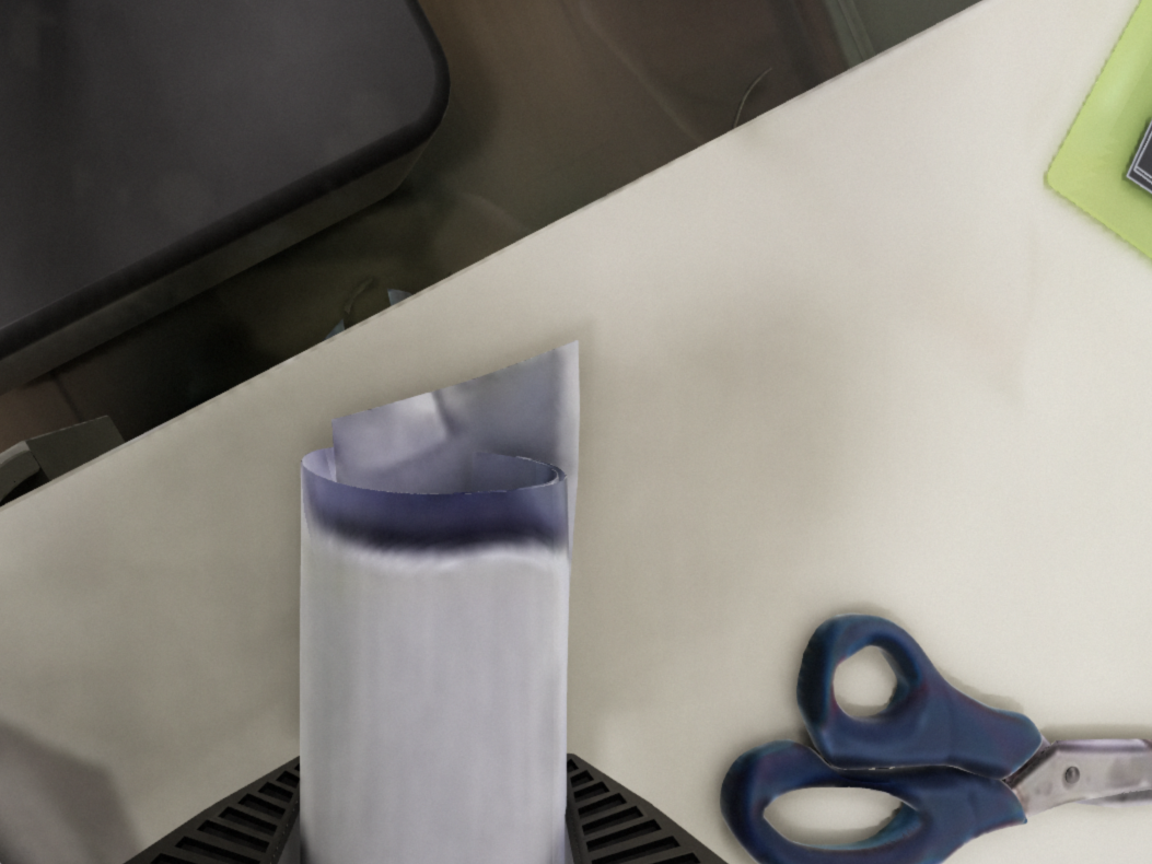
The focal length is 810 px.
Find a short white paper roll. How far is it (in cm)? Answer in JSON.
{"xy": [414, 628], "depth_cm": 12.5}
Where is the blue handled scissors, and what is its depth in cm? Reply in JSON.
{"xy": [933, 748], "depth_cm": 23.9}
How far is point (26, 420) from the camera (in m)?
0.910
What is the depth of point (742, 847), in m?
0.227
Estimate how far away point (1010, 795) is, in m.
0.247
